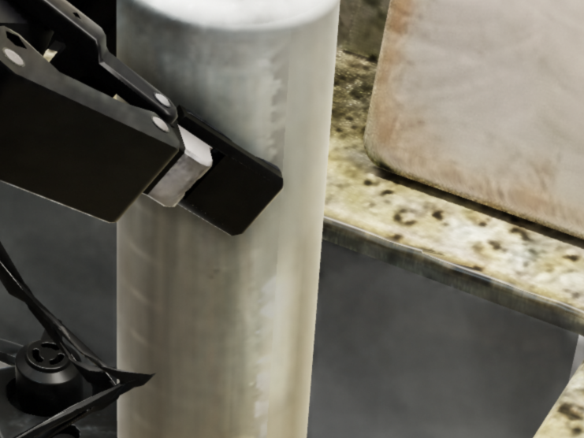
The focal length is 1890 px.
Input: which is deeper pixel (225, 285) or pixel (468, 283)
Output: pixel (468, 283)
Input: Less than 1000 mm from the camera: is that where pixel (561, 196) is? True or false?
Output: true
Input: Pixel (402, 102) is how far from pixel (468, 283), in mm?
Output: 86 mm
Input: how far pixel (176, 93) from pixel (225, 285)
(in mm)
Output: 63 mm
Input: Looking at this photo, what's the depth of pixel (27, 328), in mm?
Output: 929 mm
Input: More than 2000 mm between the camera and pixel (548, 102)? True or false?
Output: false
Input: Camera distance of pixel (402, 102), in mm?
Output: 808 mm
